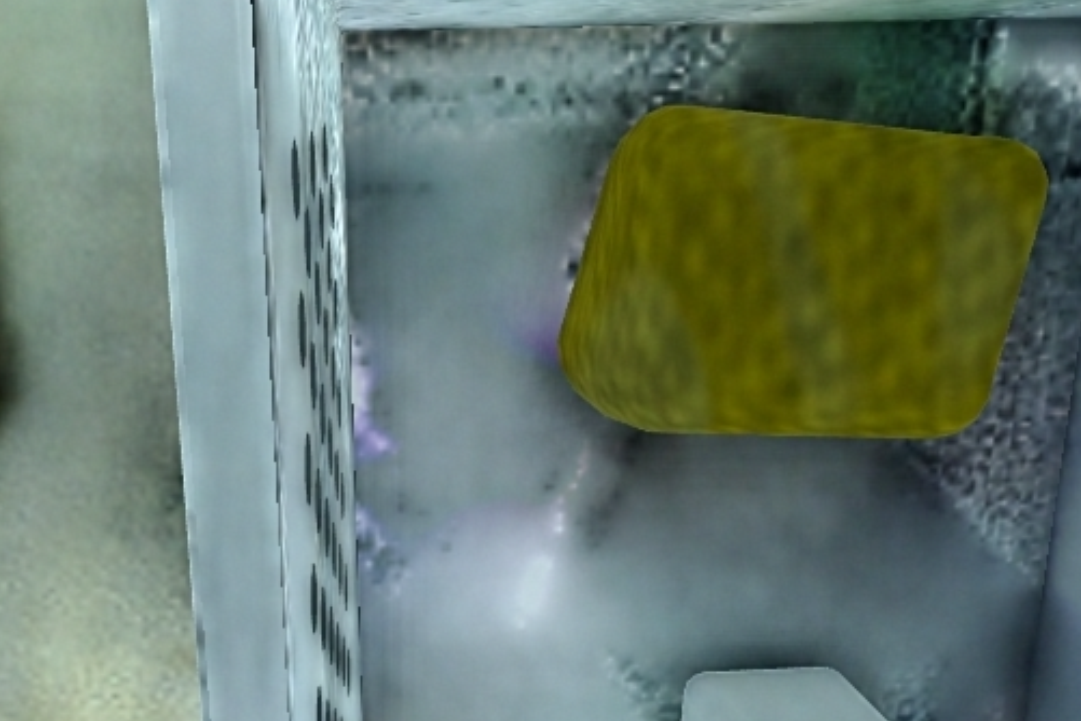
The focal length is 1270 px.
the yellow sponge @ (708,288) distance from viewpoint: 7 inches
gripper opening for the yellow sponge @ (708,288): 2 inches
